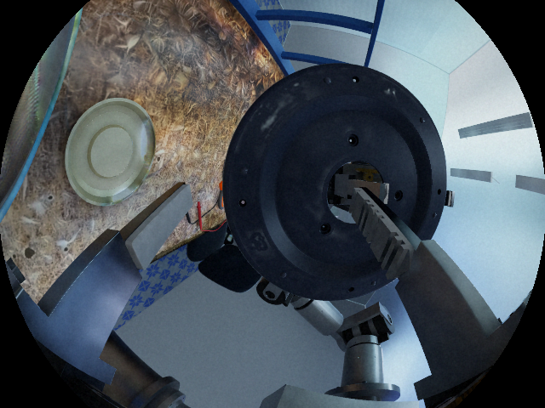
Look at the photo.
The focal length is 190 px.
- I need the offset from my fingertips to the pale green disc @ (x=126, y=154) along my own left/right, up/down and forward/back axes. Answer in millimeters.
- Left: 221mm, up: 2mm, forward: 146mm.
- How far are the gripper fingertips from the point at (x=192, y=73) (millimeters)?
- 338mm.
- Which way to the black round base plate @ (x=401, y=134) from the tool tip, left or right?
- Right.
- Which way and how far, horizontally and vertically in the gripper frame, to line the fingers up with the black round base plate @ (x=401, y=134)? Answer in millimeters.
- Right: 78mm, up: 31mm.
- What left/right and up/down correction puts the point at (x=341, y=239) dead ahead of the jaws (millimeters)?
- Right: 42mm, down: 34mm.
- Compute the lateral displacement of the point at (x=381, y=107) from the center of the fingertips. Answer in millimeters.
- Right: 60mm.
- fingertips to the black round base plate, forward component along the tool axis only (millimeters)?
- 27mm.
